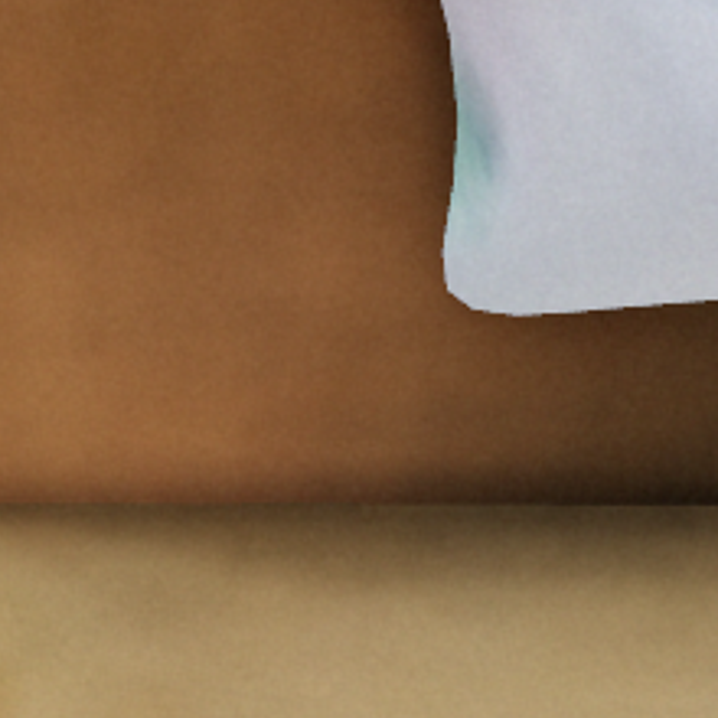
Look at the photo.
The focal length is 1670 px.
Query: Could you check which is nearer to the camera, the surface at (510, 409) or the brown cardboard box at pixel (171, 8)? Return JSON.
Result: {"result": "brown cardboard box at pixel (171, 8)"}
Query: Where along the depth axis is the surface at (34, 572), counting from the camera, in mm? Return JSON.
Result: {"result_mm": 166}
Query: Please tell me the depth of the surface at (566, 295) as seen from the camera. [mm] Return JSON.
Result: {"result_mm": 146}
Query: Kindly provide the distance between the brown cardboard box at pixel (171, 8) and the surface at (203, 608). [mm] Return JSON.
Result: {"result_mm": 67}
